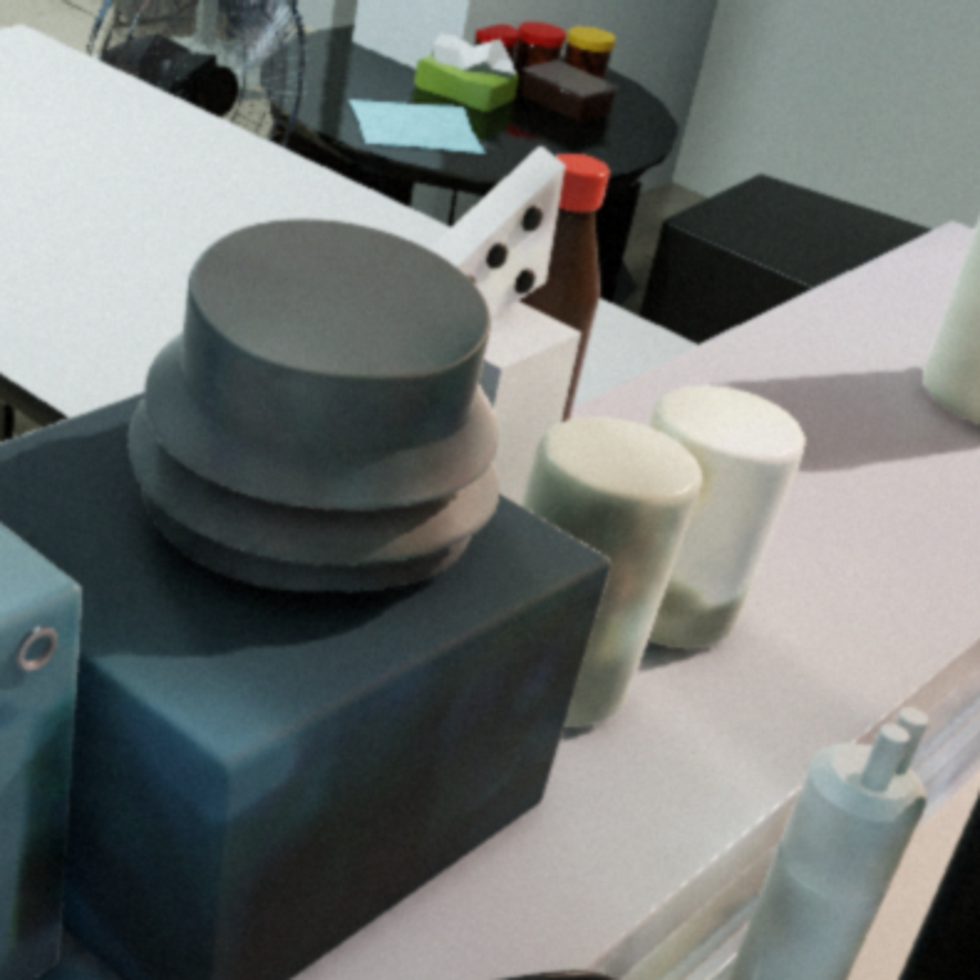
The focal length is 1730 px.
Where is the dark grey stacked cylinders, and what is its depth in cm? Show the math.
Position in the image: (289, 360)
Edge pixels: (139, 405), (491, 405)
Span in pixels = 491 - 139 = 352 px
True span: about 16.1 cm
Depth = focal length * true span / span in pixels = 1730 * 16.1 / 352 = 79.1 cm
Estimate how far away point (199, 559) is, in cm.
77.7
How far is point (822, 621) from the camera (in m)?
1.10
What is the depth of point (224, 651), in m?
0.74
